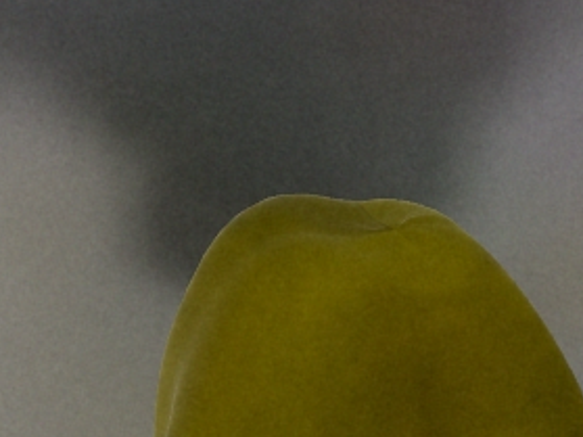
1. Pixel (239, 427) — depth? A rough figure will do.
about 15 centimetres
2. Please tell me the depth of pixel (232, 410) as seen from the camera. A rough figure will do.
about 15 centimetres
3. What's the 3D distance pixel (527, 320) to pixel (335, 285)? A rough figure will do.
about 3 centimetres
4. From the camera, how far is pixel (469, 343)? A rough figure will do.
about 16 centimetres
